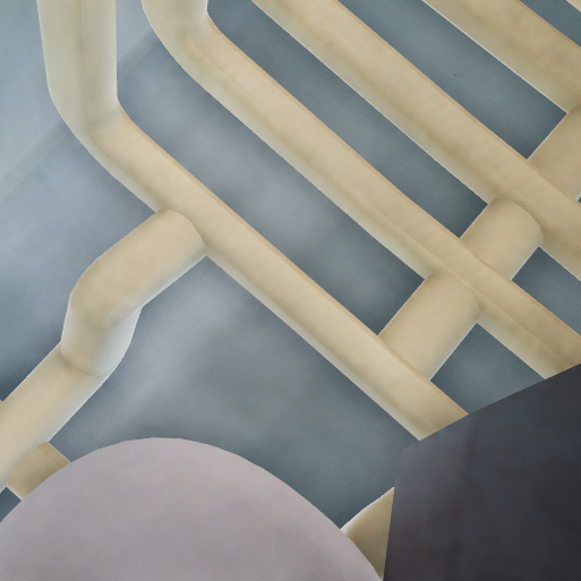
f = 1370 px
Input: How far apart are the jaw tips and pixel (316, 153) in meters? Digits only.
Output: 0.030
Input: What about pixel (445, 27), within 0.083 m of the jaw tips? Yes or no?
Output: yes
